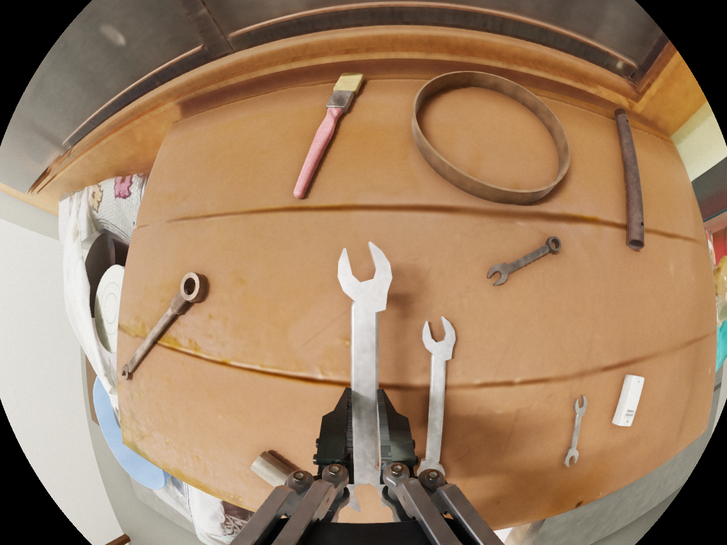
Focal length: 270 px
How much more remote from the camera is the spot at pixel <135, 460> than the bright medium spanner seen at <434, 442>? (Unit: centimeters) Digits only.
28.4

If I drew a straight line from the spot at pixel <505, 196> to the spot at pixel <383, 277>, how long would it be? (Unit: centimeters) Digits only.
12.4

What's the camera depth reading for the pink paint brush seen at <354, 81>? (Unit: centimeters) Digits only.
23.7

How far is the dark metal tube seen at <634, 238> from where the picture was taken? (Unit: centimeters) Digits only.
15.7

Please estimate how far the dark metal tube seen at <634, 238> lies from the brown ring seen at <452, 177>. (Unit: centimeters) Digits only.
19.6

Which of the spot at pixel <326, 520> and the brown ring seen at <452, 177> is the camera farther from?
brown ring seen at <452, 177>

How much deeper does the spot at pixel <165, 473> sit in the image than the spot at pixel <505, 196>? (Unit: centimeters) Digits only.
20.7

